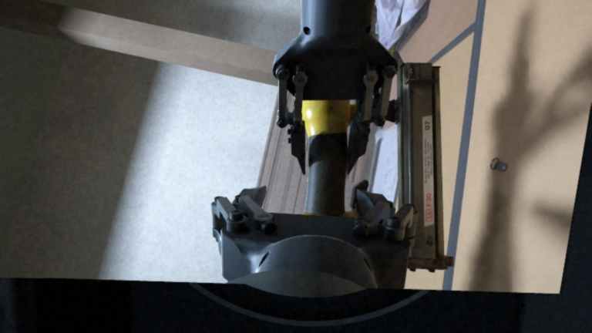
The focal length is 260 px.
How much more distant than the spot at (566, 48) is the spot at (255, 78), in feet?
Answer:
Around 3 feet
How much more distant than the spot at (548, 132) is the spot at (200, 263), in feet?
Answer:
Around 5 feet
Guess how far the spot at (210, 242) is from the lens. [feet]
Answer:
Around 5 feet
